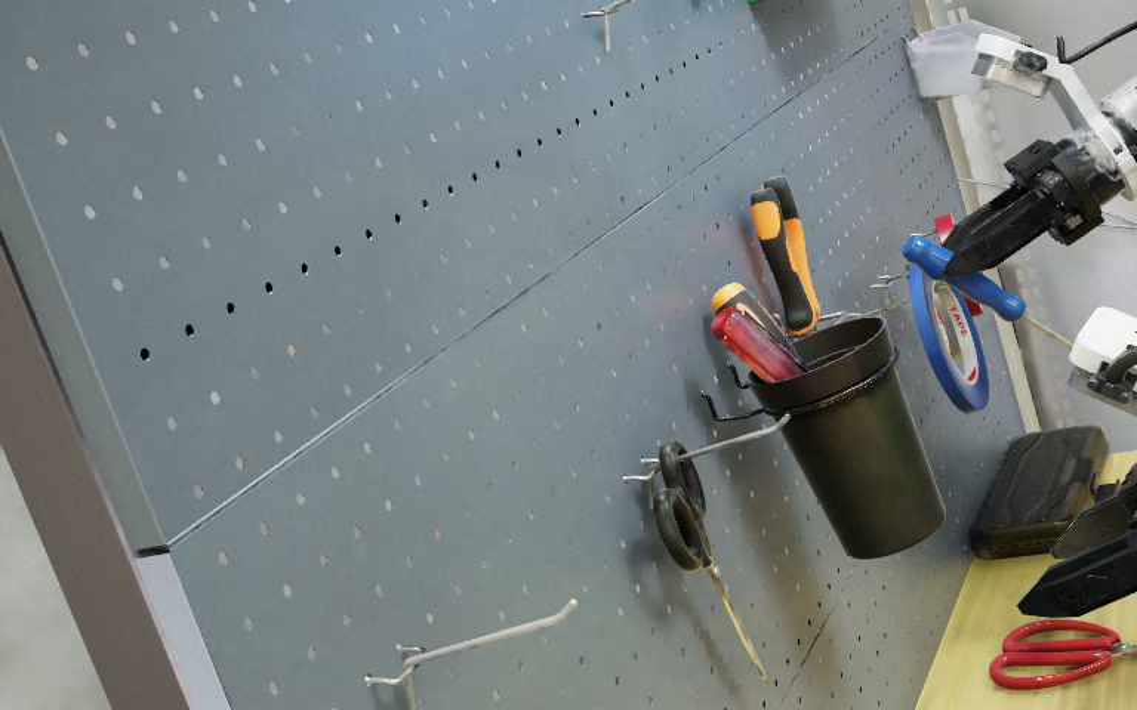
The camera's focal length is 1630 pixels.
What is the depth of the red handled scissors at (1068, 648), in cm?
113.6
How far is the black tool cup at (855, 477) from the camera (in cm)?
92.6
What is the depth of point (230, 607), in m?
0.56
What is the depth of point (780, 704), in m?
0.96
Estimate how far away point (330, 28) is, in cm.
67.3
